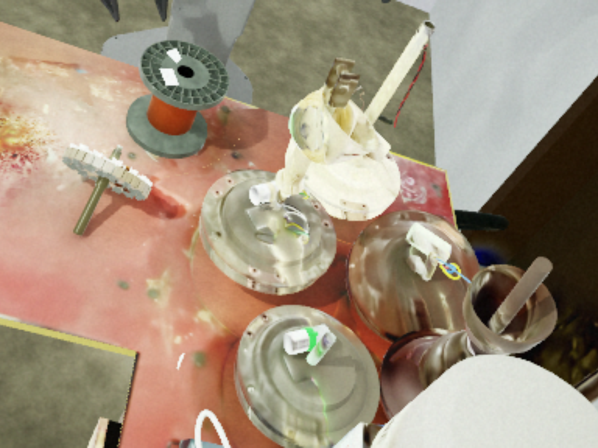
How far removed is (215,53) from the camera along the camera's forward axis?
6.535 feet

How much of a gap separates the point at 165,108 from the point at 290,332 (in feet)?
1.454

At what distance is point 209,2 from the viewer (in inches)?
73.82

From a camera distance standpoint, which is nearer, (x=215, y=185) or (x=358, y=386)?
(x=358, y=386)

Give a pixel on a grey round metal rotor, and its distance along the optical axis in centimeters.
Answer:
[108, 167], 110.6 centimeters

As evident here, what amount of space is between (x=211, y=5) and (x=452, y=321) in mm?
1034

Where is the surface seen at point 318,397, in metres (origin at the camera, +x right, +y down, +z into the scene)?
(0.026, 0.234, 1.061)

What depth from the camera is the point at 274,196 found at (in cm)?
117.8

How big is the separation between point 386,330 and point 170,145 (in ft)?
1.541

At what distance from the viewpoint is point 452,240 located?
128.0cm

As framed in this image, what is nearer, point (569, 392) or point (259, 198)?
point (569, 392)

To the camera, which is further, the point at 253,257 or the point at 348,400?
the point at 253,257

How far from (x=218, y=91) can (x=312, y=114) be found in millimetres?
304

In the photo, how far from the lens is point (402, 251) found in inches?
48.39

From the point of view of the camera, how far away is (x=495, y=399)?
2.649 feet

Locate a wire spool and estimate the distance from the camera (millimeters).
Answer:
[178,94], 1226 millimeters

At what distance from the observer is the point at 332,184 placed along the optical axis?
1339 mm

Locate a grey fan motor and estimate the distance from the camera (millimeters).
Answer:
[246,213], 1186 millimeters

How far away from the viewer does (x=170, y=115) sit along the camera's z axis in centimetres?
128.5

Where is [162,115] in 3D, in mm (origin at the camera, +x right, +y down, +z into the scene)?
(-225, -179, 1290)
